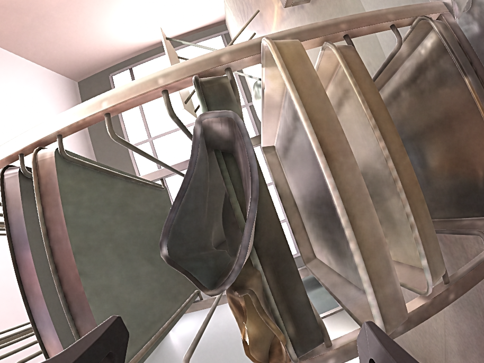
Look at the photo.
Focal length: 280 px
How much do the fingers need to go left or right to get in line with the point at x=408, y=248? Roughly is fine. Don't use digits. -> Right: ten inches.
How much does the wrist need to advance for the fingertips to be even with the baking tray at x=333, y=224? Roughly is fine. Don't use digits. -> Thirteen inches.
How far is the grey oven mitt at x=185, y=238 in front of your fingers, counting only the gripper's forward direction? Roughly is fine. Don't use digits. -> Six inches.
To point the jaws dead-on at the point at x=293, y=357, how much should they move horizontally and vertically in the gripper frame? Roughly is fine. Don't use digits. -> Right: two inches, down: eight inches.
